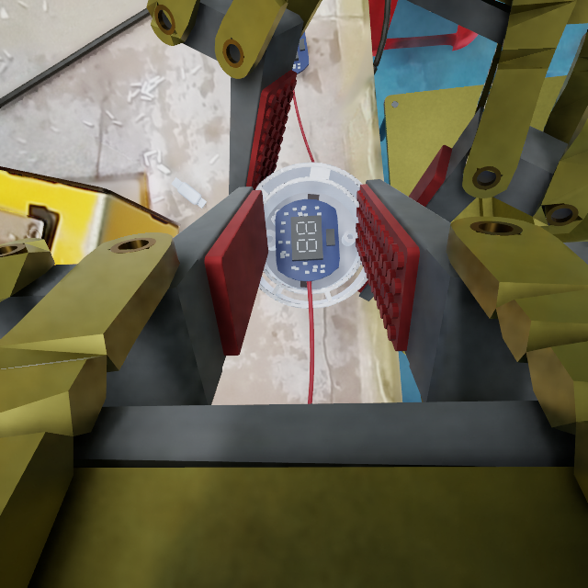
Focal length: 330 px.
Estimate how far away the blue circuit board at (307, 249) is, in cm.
12.6
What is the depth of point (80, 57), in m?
0.199
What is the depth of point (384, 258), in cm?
6.8
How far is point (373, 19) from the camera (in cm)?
79.5
